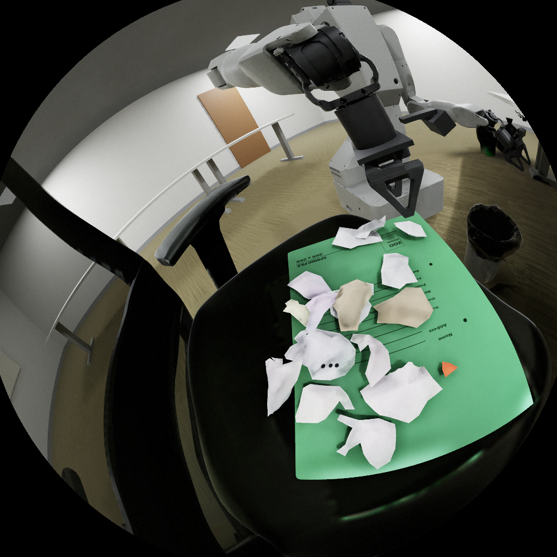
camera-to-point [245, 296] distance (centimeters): 35.8
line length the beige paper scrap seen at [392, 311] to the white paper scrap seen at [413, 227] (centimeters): 15.3
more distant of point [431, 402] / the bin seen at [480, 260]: bin seen at [480, 260]
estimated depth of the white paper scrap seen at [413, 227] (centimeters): 26.0
